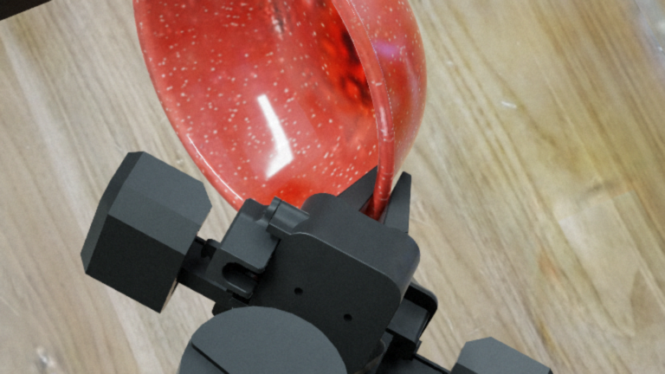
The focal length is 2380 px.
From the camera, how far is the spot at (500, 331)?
about 1.32m
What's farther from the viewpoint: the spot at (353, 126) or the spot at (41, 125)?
the spot at (41, 125)
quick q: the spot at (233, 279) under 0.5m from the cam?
nope
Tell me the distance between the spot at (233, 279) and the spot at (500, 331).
about 0.49m
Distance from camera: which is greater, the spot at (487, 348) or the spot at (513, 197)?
the spot at (513, 197)
